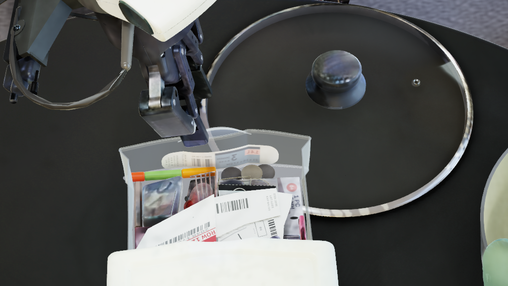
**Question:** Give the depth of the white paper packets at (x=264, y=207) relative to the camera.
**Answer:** 112.7 centimetres

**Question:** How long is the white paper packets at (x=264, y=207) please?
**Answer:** 5.5 centimetres

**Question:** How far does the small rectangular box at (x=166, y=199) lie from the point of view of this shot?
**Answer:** 114.0 centimetres

